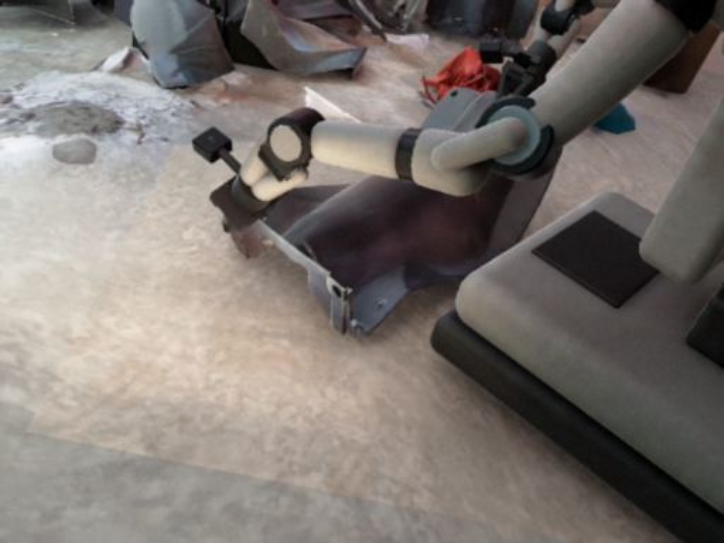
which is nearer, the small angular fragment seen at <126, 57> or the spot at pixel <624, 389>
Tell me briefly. The spot at pixel <624, 389>, it seems.
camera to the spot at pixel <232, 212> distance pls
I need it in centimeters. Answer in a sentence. The camera is 112.3 centimetres from the spot at pixel <232, 212>.
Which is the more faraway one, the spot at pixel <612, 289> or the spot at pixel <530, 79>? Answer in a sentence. The spot at pixel <530, 79>, it's more distant.
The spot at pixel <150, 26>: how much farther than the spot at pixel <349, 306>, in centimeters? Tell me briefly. 57.1 centimetres.
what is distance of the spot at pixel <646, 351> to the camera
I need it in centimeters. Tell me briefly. Close to 105.4 centimetres.
